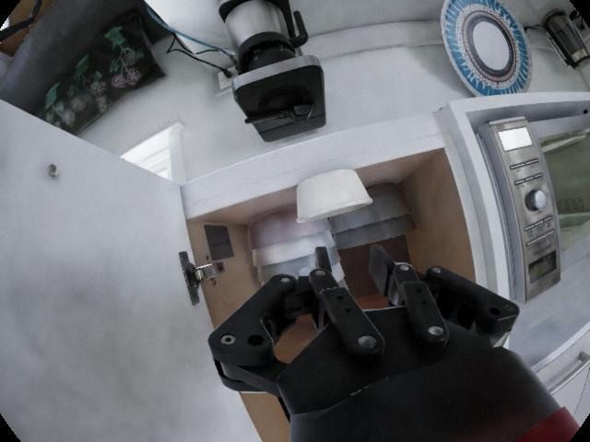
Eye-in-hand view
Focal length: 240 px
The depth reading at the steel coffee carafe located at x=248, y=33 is 407 mm.
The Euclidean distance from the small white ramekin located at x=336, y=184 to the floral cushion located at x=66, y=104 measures 1233 mm.
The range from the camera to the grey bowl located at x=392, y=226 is 399 mm.
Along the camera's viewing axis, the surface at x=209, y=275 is 309 mm out.
